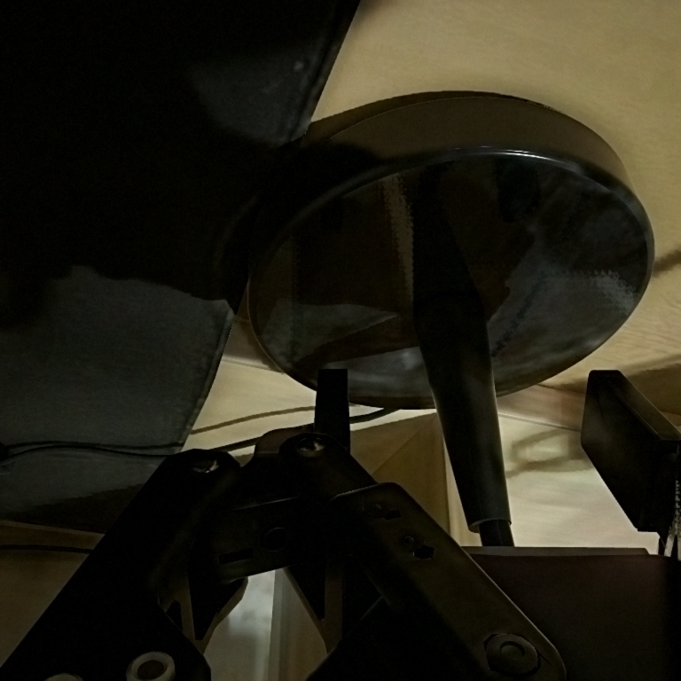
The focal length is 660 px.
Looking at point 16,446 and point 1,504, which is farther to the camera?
point 1,504

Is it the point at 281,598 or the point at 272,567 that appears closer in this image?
the point at 272,567

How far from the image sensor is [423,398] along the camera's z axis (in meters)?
0.238

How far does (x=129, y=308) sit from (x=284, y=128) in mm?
84

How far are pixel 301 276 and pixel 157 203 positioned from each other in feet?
0.159

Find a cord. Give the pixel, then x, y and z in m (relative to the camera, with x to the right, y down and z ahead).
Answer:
[9,458], at (-0.144, 0.051, 0.287)

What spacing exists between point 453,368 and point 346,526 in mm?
90

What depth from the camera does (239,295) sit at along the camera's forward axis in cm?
21.8

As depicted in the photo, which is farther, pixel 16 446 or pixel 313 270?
pixel 16 446

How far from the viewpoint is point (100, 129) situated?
17.2 cm

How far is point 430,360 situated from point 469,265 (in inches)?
1.11

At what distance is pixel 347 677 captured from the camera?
0.250ft

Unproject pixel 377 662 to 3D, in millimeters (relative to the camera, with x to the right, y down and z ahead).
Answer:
(4, 38, 78)

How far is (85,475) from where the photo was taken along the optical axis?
1.053 feet

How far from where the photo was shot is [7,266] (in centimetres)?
20.2

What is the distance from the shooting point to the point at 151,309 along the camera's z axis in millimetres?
218

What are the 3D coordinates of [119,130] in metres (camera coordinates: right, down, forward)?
(-0.057, -0.054, 0.172)

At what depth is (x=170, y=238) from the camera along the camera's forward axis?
0.658ft
